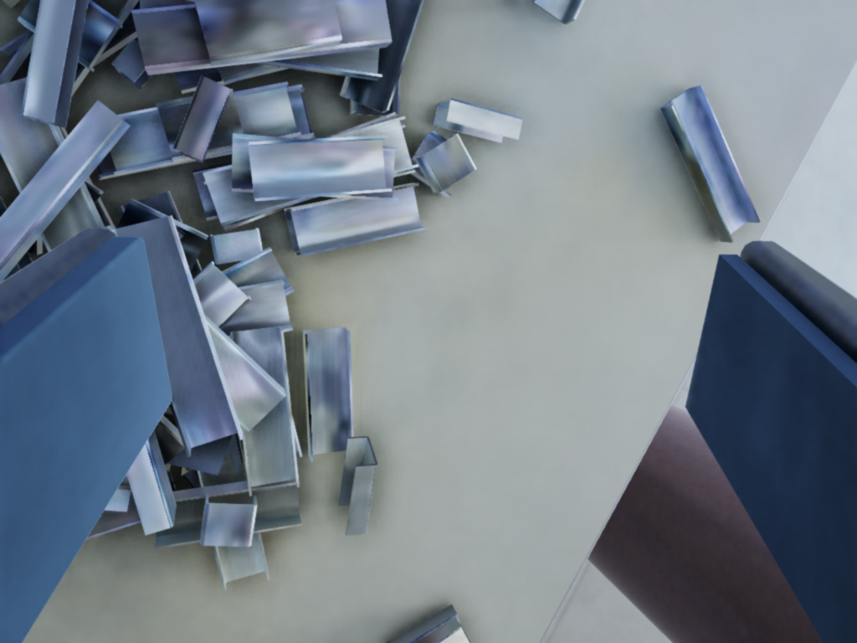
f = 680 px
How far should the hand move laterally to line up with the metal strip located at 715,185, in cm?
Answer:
It comes to 9.4 centimetres right.
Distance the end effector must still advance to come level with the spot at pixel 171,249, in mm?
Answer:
70 millimetres or so.
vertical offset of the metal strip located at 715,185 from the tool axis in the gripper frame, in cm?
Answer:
It's 2.5 centimetres down in the gripper's frame.
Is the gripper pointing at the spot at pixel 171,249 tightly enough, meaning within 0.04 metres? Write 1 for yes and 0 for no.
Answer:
0
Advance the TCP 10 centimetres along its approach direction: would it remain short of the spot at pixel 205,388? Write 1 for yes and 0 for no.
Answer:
0
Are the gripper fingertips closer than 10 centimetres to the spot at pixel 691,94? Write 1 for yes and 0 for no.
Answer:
0
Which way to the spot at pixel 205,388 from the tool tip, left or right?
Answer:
Confirmed: left.
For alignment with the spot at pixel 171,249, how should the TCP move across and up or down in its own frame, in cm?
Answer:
Move 5.7 centimetres left and 1.7 centimetres down.
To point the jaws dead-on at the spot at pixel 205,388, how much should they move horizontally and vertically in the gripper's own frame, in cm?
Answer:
Move 5.2 centimetres left and 4.8 centimetres down.
